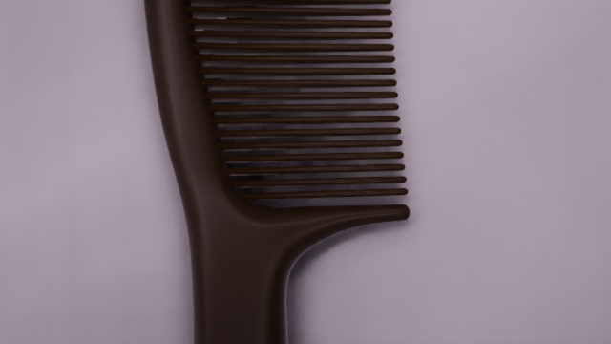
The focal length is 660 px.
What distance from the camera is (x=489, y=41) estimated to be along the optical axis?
5.53 inches

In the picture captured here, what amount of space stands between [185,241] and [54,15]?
54 millimetres

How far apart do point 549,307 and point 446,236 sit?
2.6 centimetres

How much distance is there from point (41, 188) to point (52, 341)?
0.03 m

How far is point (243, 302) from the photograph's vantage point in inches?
4.83

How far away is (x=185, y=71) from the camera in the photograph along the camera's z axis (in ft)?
0.42

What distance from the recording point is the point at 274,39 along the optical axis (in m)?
0.13

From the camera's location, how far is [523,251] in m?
0.14

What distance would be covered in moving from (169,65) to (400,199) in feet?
0.18

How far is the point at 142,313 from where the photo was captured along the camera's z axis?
0.13 metres

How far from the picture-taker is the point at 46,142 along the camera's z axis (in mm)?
134

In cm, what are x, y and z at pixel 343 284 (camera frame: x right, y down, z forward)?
(0.8, 2.3, 13.5)

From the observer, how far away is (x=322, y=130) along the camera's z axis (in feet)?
0.43

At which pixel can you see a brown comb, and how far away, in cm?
(244, 245), 12.4 cm

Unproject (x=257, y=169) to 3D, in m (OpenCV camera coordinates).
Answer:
(-0.009, 0.000, 0.129)
